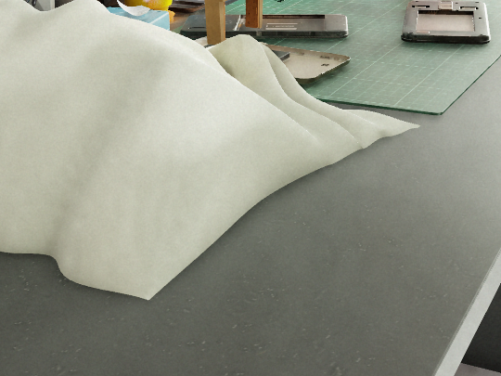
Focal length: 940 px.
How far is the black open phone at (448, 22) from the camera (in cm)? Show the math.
Physical size ≈ 7.3 cm
Endpoints: (403, 21), (487, 23)
Apparent size = √((487 − 403)² + (23 − 21)²) = 84 px
Distance from the camera = focal length × physical size / apparent size = 940 × 7.3 / 84 = 81.7 cm
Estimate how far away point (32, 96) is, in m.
0.509
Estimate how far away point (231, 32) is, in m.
0.856
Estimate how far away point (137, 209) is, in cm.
46.5
